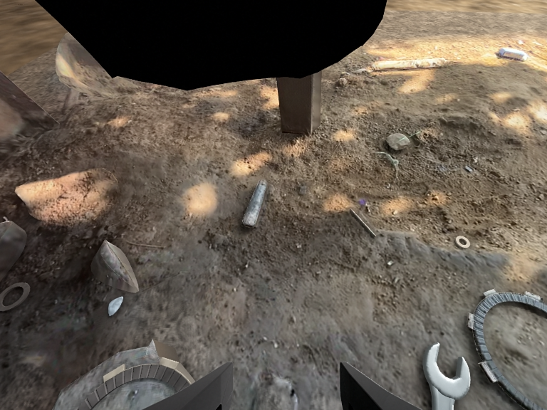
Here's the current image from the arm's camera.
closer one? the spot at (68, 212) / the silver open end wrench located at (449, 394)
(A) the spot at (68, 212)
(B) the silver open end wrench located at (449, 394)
B
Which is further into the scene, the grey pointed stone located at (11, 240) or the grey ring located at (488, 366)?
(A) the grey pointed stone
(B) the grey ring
A
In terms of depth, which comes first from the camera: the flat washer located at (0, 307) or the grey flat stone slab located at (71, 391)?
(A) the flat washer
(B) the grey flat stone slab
B
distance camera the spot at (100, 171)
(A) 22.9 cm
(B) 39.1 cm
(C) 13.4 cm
B
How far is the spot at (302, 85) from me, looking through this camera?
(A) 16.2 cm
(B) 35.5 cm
B
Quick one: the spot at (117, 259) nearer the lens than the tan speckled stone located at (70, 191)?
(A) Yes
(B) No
A
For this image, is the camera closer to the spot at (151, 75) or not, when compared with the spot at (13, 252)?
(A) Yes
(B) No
A
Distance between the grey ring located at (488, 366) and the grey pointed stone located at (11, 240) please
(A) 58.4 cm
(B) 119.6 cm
A
